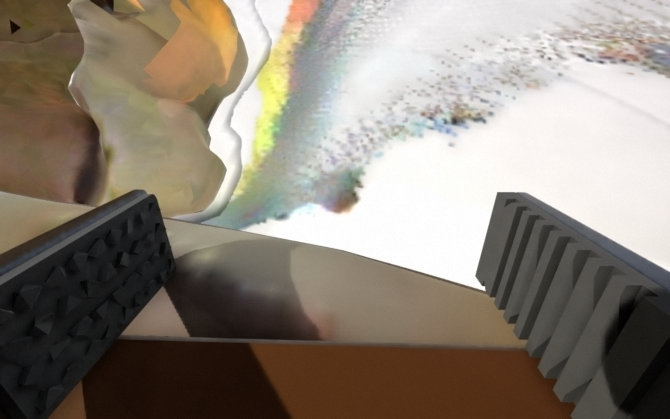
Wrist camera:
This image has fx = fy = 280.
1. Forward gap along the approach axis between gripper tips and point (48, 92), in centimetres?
It's 15.9 cm.
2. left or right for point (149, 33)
Point (149, 33)? left.
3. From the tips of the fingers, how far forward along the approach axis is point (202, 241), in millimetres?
11 mm more.
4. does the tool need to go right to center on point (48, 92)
No.
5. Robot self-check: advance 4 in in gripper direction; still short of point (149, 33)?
Yes.
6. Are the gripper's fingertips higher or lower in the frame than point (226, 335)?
The gripper's fingertips are higher in the frame.
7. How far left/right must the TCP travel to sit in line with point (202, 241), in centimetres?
Just about 3.9 cm left.
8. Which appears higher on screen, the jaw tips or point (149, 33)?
Point (149, 33) is higher in the 2D image.
